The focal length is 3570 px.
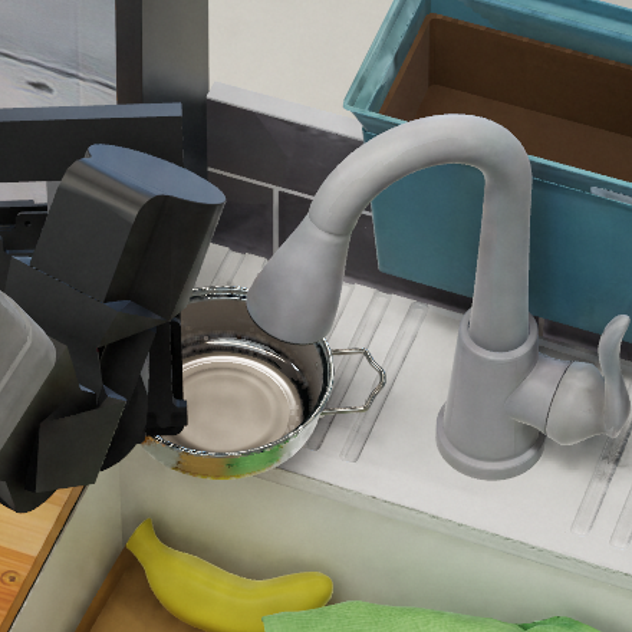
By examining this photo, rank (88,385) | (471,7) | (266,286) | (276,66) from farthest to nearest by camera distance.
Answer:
(276,66), (471,7), (266,286), (88,385)

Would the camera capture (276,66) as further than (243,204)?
Yes

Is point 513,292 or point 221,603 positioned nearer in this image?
point 513,292

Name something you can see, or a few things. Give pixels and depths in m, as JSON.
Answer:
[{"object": "grey faucet", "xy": [302, 302], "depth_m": 1.463}, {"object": "tap lever", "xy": [601, 411], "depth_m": 1.551}, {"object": "yellow toy banana", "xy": [216, 606], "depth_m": 1.632}]

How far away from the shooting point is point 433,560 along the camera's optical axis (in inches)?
63.34

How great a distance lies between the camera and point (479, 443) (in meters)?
1.58

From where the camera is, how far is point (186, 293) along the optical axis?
4.531 ft

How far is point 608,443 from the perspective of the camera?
160.9cm

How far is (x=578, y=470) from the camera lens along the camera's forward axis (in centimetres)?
159.6

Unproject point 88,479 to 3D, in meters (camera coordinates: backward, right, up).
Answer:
(-1.347, -0.086, -0.062)

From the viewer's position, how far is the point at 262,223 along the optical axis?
166.1 cm

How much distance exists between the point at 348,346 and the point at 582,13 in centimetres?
19.7

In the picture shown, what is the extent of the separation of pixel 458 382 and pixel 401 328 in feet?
0.31

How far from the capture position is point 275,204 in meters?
1.65

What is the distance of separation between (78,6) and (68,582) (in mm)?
262

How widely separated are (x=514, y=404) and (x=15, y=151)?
26.8cm

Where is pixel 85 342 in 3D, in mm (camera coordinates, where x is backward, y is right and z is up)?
(-1348, -87, -10)

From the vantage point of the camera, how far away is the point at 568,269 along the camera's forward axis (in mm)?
1555
